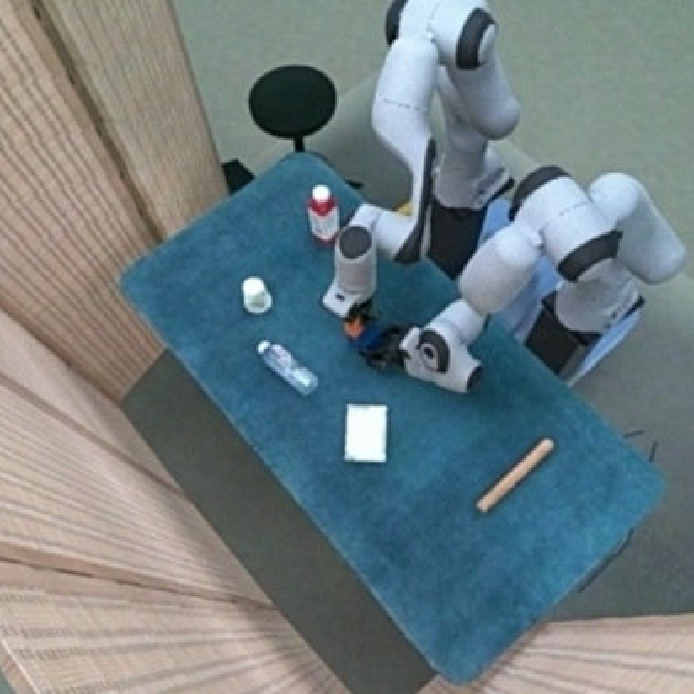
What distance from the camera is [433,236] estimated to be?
1980 millimetres

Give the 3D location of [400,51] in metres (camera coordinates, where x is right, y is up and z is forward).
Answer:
(0.096, 0.533, 1.165)

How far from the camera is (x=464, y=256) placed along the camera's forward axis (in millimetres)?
2071

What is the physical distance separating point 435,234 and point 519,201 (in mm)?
850

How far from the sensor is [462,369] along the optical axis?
1.392 metres

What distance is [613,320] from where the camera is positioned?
1.632m

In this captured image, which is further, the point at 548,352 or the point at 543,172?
the point at 548,352

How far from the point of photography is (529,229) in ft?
3.642

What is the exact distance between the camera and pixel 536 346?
182.3 cm

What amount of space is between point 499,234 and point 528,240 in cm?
5.0

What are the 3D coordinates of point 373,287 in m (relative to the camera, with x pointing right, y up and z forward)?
(0.058, 0.131, 1.382)

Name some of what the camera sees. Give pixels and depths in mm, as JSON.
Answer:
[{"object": "white flat tray", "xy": [366, 437], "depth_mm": 1540}, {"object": "clear plastic water bottle", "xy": [285, 361], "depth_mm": 1584}]

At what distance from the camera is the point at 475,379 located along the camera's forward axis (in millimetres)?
1420

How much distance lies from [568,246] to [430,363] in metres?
0.438

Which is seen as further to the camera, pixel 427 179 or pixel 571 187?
pixel 427 179

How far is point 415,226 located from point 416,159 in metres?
0.131

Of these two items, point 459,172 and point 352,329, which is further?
point 459,172

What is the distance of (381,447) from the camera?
5.013 feet
